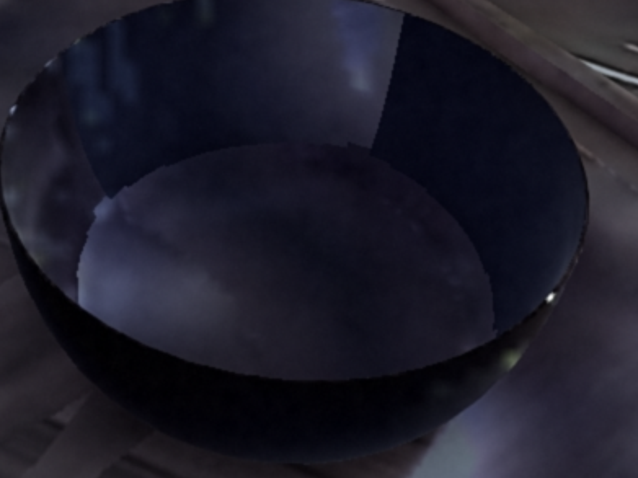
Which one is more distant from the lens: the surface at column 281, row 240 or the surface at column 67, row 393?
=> the surface at column 281, row 240
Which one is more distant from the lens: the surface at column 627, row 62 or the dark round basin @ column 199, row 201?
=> the surface at column 627, row 62
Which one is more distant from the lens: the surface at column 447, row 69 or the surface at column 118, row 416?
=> the surface at column 447, row 69
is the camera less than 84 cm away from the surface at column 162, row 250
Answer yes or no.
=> yes
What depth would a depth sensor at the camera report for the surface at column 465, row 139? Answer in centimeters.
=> about 47.1 cm
